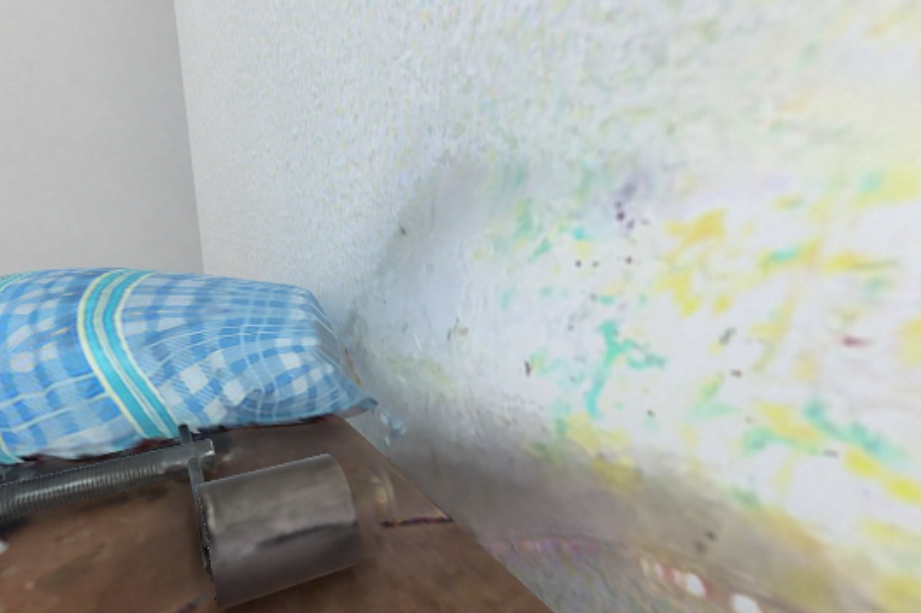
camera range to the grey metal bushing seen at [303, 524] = 184mm
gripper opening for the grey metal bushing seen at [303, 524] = 51mm
